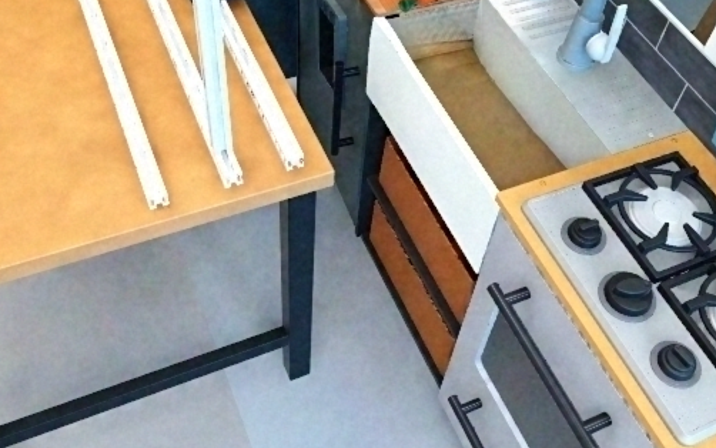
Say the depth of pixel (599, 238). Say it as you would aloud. thirty-two inches
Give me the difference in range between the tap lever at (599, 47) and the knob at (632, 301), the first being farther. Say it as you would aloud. seven inches
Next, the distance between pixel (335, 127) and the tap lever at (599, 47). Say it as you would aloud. eighteen inches
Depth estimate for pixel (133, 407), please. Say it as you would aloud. fifty inches
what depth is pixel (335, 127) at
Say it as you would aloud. fifty inches
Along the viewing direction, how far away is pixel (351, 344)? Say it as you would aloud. fifty-three inches
